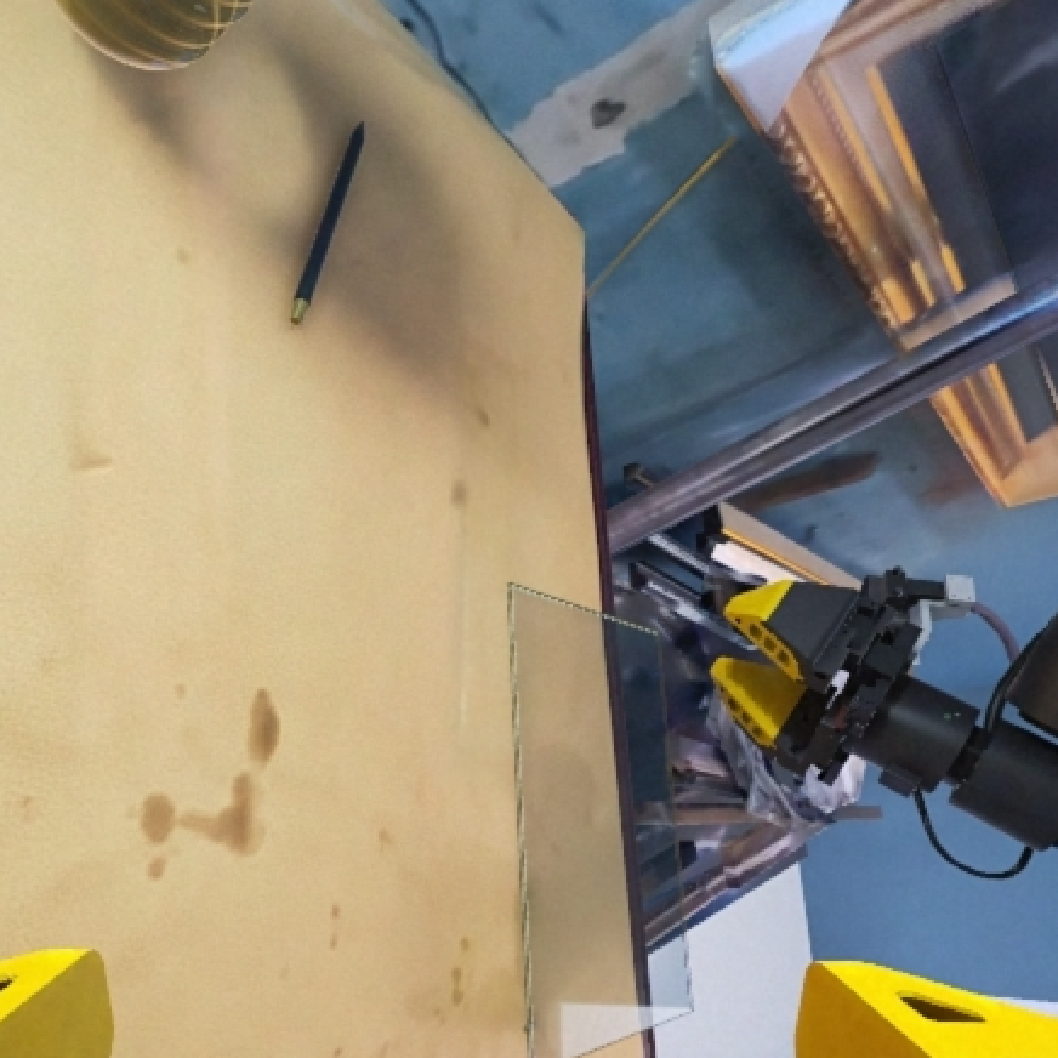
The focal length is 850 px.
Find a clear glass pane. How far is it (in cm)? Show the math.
Position in the image: (612, 709)
Edges: (591, 609), (611, 1045)
Size in pixels = √((611 − 591)² + (1045 − 609)²) = 436 px
Physical size ≈ 25.5 cm
Distance = focal length × physical size ÷ size in pixels = 850 × 25.5 ÷ 436 = 49.7 cm
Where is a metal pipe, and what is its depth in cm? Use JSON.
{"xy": [692, 496], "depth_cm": 75.3}
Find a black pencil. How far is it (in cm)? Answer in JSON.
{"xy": [343, 168], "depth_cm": 43.4}
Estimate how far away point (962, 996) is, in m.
0.077
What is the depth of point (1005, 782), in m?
0.452
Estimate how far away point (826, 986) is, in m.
0.084
